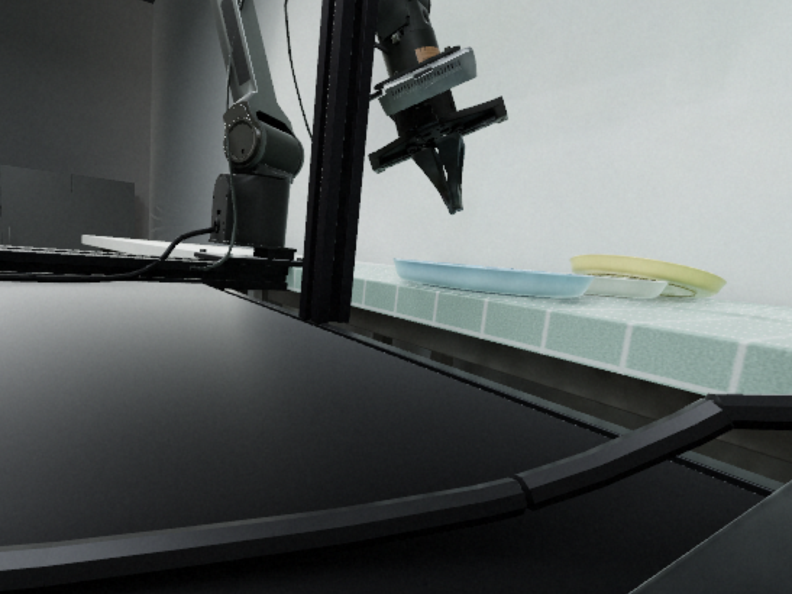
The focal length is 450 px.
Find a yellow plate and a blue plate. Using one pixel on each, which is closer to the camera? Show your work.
Yellow plate: pixel (645, 270), depth ≈ 54.9 cm
Blue plate: pixel (448, 271), depth ≈ 36.5 cm
Comparison: 36.5 < 54.9
Closer: blue plate
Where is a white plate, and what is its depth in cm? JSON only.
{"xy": [613, 283], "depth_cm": 46.8}
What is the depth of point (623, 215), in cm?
80.7
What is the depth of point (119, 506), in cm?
8.2
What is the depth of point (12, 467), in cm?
9.1
